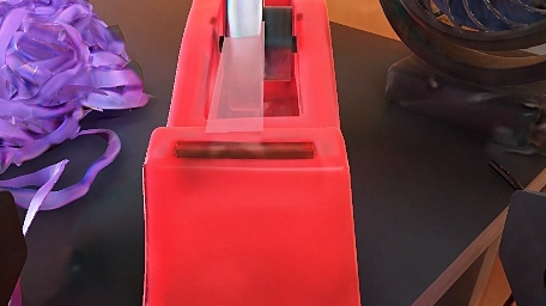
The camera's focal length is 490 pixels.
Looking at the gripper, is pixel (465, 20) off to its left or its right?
Confirmed: right.
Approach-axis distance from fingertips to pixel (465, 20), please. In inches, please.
6.5 in ahead.
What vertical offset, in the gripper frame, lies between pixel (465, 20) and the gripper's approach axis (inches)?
It's 0.4 in up.
